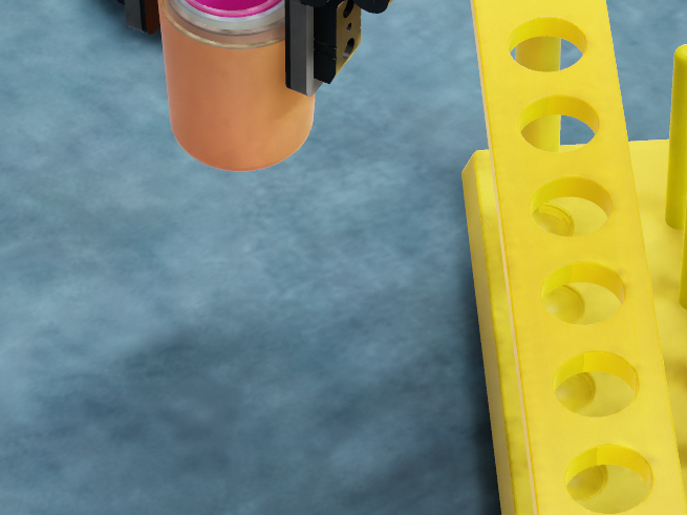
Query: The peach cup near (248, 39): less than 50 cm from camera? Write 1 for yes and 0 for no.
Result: 0
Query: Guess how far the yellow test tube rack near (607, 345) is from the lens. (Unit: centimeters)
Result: ~102 cm
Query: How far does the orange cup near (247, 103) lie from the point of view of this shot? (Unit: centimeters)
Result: ~107 cm
